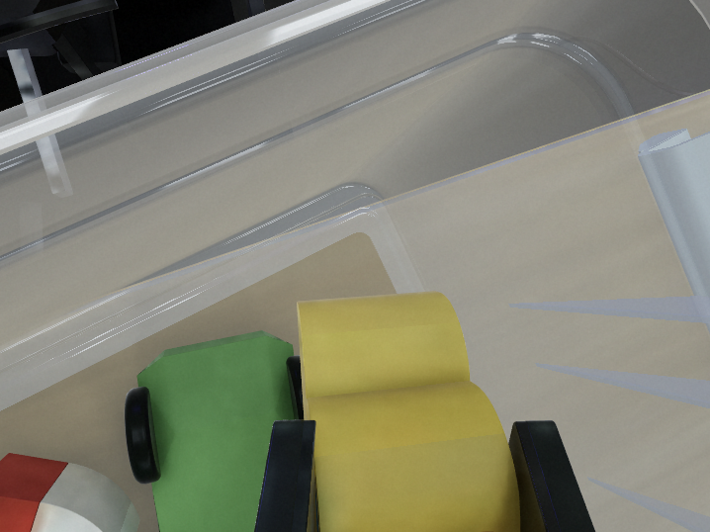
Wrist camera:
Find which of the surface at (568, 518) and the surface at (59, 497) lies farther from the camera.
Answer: The surface at (59, 497) lies farther out.
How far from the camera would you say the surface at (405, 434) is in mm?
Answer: About 85mm.
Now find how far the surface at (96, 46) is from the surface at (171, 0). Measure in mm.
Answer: It's about 721mm.
